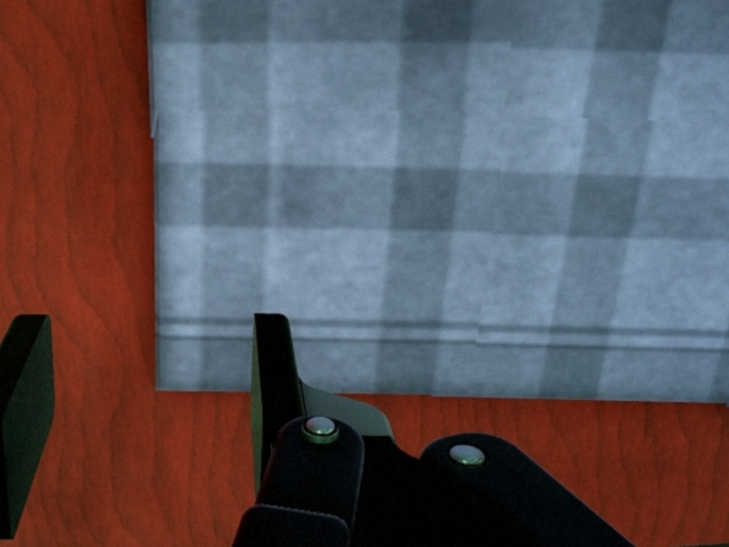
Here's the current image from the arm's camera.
Are my finger tips less than 180 mm off from the spot at [507, 57]? -> Yes
Looking down from my wrist, is the spot at [119, 333] off to my left? -> Yes
Need the left-right offset of the spot at [44, 279] wrt the fingertips. -> 26 mm to the left
